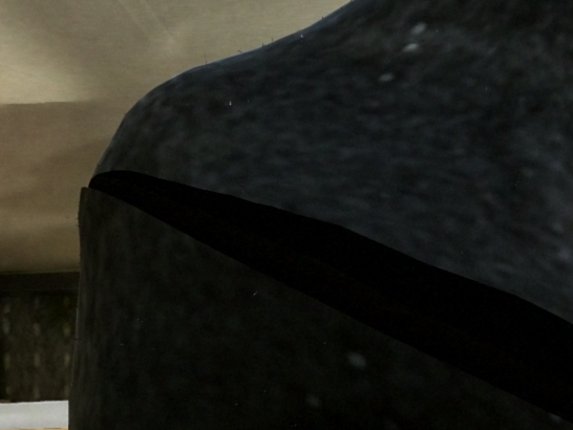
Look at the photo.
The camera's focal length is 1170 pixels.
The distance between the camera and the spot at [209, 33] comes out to 384 millimetres.
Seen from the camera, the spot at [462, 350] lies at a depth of 106 millimetres.
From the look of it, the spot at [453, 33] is 129 millimetres from the camera.
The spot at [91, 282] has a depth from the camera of 115 millimetres.
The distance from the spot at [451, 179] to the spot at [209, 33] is 281 millimetres.
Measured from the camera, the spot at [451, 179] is 112 millimetres away.
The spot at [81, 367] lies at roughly 115 millimetres from the camera.
